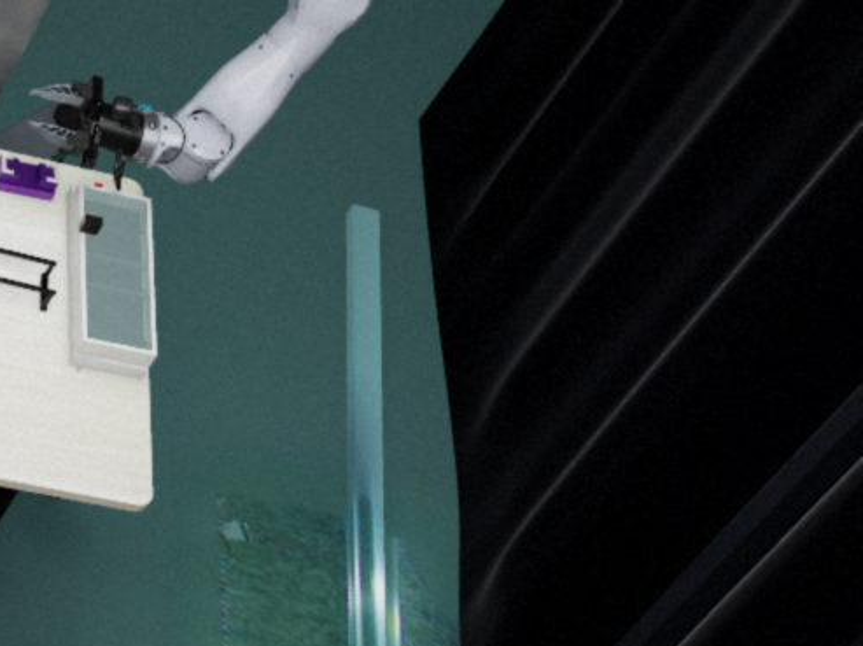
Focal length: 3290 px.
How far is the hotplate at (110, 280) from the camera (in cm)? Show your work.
Physical size ≈ 13.0 cm
Edge pixels: (66, 281), (154, 280)
Size in the image = √((154 − 66)² + (281 − 280)²) = 88 px
Depth = focal length × physical size ÷ size in the image = 3290 × 13.0 ÷ 88 = 486.0 cm
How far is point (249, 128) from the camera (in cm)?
476.2
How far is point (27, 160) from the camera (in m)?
5.026
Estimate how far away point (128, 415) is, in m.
4.826
